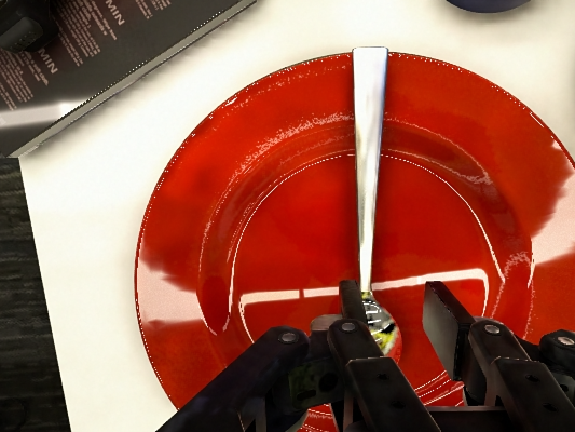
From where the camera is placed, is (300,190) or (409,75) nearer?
(409,75)

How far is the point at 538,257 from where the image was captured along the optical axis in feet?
0.695

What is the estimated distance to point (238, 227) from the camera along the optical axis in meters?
0.233

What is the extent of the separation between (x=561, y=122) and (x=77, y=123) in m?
0.282

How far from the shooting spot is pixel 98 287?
0.248m

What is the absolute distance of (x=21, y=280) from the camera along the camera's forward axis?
1.053 m

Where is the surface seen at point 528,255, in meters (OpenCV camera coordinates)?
(0.136, 0.022, 0.214)

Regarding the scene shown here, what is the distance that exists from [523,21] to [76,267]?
30.0cm

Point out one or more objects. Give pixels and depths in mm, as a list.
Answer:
- metal spoon (370, 126): 199 mm

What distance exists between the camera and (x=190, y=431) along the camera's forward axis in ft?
0.255

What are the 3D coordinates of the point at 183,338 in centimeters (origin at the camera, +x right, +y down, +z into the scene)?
(-6.0, 7.1, 22.8)

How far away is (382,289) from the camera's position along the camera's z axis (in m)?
0.231

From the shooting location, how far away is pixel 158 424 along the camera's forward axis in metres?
0.259

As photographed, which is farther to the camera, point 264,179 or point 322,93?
point 264,179

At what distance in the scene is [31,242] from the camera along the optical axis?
1.035 meters

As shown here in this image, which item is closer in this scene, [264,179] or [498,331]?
[498,331]

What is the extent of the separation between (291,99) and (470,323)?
13.7 cm

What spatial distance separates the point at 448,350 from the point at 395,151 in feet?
0.404
